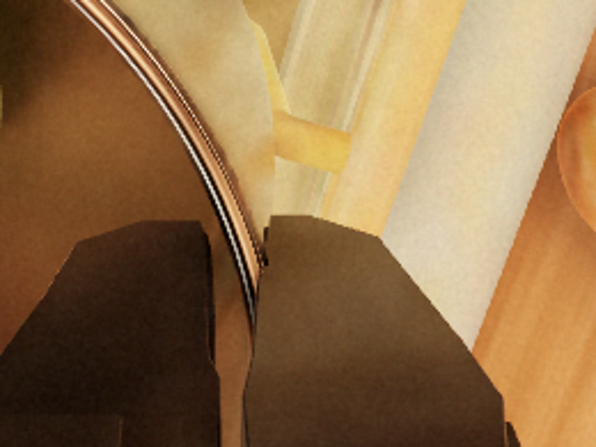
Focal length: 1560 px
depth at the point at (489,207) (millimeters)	215
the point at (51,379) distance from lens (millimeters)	105
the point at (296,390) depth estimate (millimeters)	99
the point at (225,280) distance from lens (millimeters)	190
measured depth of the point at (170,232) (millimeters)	130
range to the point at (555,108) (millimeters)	211
